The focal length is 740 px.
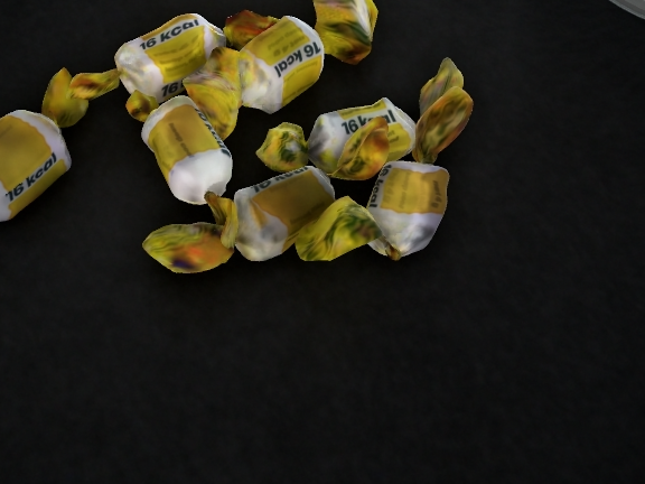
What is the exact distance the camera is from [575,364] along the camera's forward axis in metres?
0.158

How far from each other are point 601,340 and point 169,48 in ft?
0.381

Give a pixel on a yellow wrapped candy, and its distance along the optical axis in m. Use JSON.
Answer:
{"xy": [291, 53], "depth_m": 0.175}

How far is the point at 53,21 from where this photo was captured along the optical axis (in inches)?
7.48

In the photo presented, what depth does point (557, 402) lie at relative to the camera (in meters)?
0.154

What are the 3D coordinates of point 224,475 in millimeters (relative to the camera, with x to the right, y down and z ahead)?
(-19, 45, 141)

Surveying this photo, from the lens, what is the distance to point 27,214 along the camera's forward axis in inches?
6.43

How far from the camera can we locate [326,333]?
0.156 meters

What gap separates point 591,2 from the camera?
0.683 ft

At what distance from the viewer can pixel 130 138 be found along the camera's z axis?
175 mm

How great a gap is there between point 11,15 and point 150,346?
101 mm

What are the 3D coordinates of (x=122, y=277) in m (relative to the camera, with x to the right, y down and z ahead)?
(-0.044, 0.008, 0.158)

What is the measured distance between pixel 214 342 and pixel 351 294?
1.24 inches

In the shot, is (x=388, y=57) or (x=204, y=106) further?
(x=388, y=57)

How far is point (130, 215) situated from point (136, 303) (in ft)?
0.071

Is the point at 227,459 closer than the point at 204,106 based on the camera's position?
Yes

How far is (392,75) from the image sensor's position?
191mm
